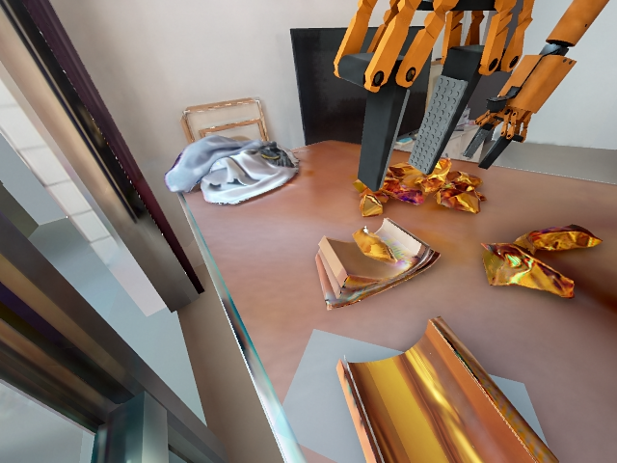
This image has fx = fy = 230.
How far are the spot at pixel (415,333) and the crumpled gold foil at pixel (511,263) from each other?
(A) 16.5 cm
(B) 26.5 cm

(A)

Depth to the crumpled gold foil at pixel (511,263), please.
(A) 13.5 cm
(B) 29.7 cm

(B)

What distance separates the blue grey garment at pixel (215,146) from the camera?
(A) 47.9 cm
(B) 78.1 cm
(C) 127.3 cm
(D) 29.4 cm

(B)

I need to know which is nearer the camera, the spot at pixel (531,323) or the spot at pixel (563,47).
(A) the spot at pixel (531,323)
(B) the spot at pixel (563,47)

(A)

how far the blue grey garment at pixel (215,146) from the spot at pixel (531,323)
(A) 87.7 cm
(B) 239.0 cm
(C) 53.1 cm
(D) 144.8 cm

(A)

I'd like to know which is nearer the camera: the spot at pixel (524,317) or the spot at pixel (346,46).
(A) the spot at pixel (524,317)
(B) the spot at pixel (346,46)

(B)

